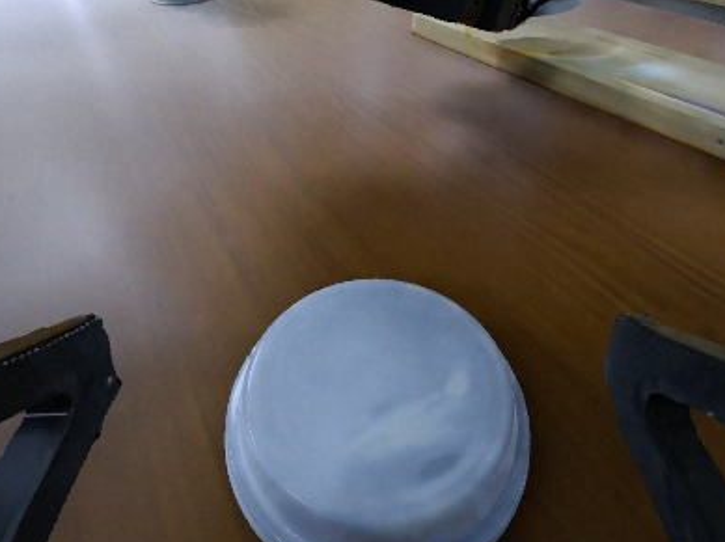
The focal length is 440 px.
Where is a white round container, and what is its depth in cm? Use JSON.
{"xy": [386, 488], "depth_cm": 9.1}
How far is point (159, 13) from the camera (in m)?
0.413
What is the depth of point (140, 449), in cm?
11.5
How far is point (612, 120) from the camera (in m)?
0.250
